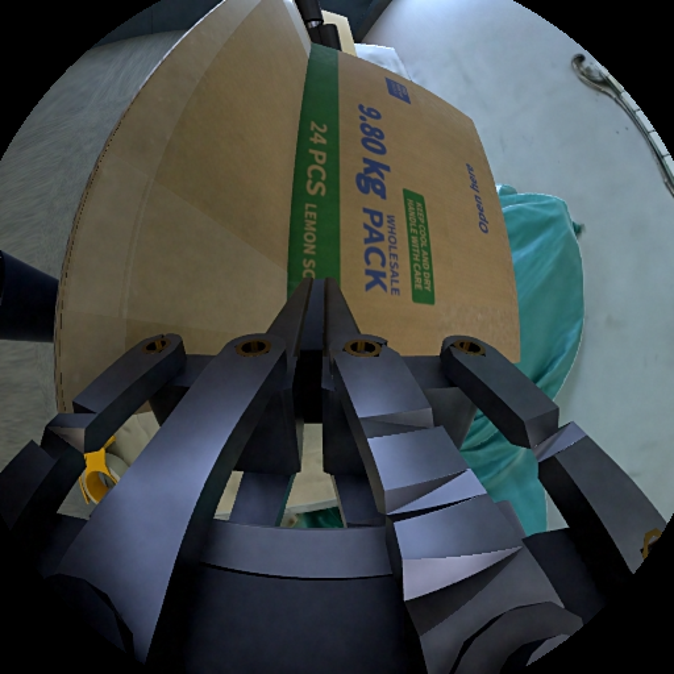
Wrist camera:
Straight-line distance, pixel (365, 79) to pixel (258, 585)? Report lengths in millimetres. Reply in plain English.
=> From pixel (365, 79) to pixel (258, 585) it is 410 mm.
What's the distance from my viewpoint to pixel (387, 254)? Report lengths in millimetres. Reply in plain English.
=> The z-distance from the camera to pixel (387, 254) is 208 mm.
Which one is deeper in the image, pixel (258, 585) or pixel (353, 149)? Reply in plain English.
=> Looking at pixel (353, 149) and pixel (258, 585), the one further back is pixel (353, 149).
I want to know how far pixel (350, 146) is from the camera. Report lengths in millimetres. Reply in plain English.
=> The distance from the camera to pixel (350, 146) is 201 mm.
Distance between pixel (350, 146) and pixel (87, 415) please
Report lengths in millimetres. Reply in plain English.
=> The 3D distance between pixel (350, 146) and pixel (87, 415) comes to 265 mm.
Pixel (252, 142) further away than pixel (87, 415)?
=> yes
